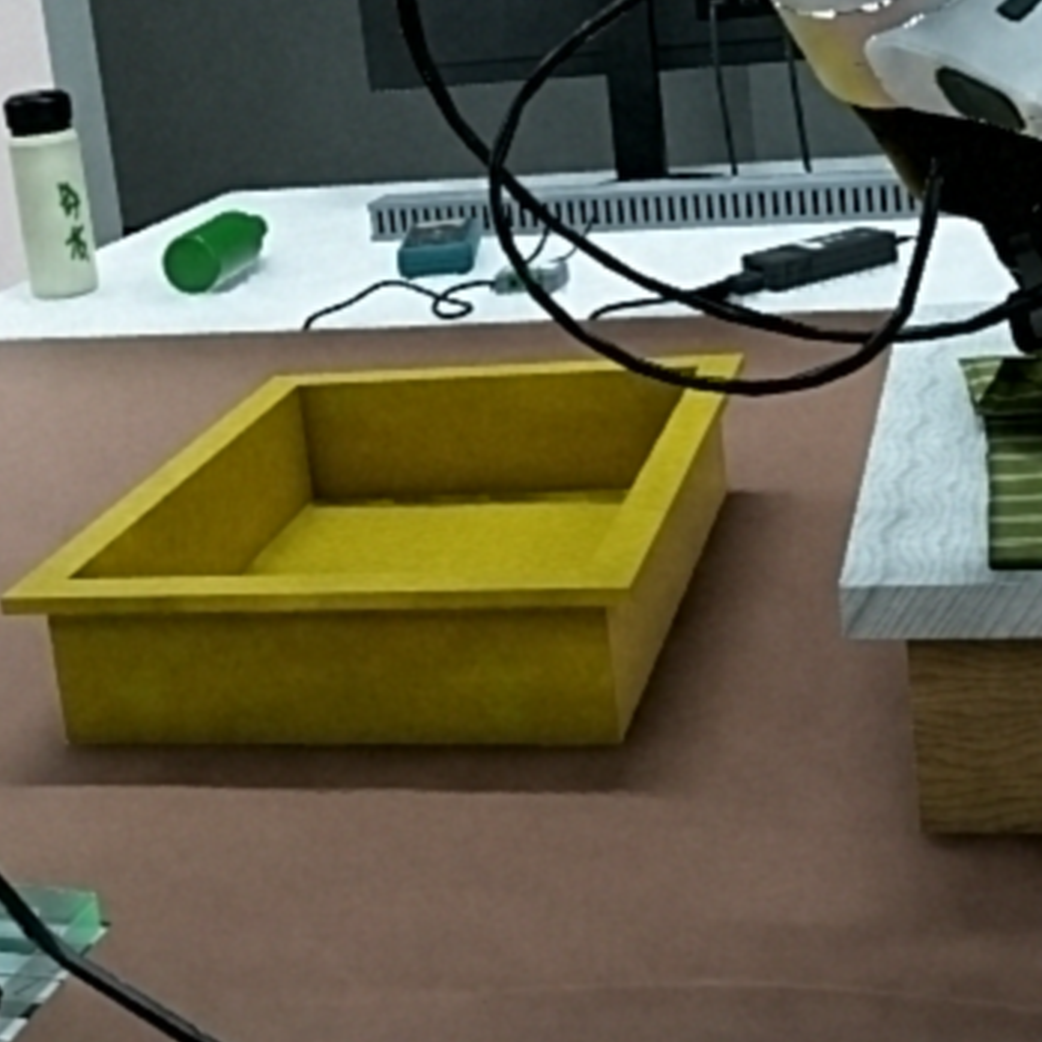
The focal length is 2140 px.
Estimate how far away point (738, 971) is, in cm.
70.9
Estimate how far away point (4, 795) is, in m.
0.918
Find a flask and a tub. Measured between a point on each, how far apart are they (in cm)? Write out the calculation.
Flask: pixel (58, 255), depth ≈ 203.1 cm
Tub: pixel (270, 589), depth ≈ 90.9 cm
Gap across the image ≈ 32.4 cm
Depth gap = 203.1 - 90.9 = 112.2 cm
Total distance = sqrt(gap across the image^2 + depth gap^2) = sqrt(32.4^2 + 112.2^2) = 116.8 cm
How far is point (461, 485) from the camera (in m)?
1.245
